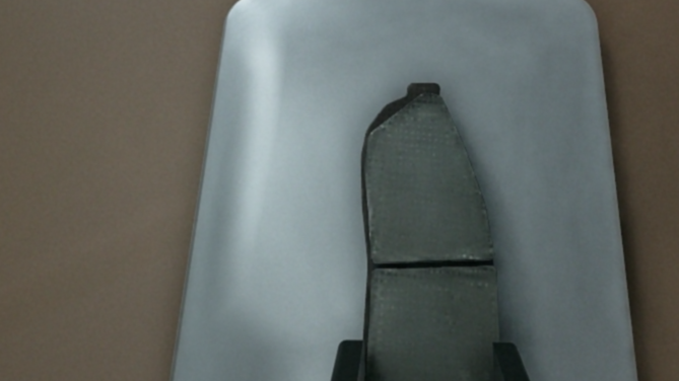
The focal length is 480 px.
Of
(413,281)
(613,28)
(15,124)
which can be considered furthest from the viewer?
(15,124)

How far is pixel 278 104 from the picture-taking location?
0.169 metres

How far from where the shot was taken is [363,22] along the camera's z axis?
17.1 cm

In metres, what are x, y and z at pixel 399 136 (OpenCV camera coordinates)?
(0.017, -0.016, 0.135)

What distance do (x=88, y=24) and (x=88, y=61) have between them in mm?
17

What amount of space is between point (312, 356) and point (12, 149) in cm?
14.2

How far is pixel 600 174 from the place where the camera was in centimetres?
14.4

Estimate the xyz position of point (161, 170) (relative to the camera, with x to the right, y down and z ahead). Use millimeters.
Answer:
(-64, -8, 189)

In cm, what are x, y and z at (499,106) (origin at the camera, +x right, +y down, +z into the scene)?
(5.5, -2.8, 15.5)

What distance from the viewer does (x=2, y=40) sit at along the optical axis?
0.703 ft

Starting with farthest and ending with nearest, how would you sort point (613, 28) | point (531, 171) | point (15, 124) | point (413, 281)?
point (15, 124) > point (613, 28) > point (531, 171) > point (413, 281)

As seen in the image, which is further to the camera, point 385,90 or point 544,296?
point 385,90

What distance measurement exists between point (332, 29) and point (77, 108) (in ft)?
0.345

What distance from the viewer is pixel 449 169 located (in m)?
0.131

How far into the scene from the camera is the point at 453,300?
0.124 m

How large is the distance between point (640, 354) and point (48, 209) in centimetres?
21.1

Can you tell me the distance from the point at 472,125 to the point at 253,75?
7.9cm

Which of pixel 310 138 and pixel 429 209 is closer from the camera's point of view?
pixel 429 209

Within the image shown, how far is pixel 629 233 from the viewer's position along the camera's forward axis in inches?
6.04

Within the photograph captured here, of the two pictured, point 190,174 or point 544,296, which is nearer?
point 544,296

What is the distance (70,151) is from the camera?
7.75 inches

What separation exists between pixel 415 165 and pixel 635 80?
10.1 centimetres

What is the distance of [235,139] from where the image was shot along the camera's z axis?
0.554 ft
